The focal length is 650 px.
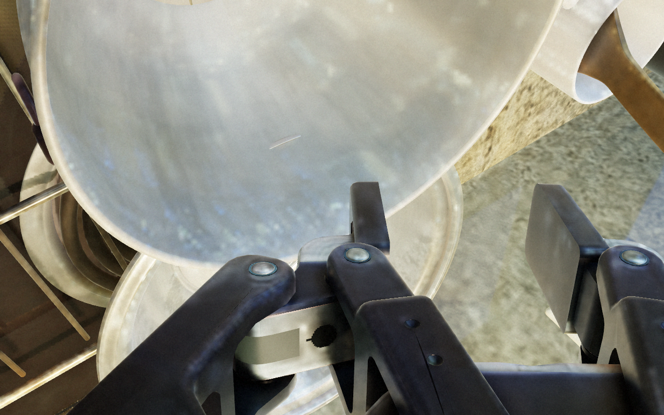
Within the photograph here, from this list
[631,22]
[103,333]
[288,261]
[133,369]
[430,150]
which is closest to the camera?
[133,369]

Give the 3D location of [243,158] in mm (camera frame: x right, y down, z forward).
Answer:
(-40, -22, 292)

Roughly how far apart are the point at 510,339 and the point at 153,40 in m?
0.395

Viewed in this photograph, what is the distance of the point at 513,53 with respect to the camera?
271 millimetres

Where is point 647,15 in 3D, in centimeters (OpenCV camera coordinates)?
(20.4, -12.4, 41.8)

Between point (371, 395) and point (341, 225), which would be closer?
point (371, 395)

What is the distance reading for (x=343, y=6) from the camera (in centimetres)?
31.3

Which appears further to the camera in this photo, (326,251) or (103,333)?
(103,333)

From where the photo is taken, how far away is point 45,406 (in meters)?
0.478

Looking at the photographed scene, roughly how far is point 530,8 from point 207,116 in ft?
0.482

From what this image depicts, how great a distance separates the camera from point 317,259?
0.442ft

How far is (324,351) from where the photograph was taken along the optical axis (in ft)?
0.411

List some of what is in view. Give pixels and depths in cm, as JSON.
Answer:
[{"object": "wire rack", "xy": [36, 382], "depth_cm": 41.0}]

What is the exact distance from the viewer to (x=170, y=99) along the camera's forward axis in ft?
0.946

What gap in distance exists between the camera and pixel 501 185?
0.656m

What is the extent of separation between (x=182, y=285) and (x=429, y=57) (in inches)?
8.87

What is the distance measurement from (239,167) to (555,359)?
1.201 feet

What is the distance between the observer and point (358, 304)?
0.109m
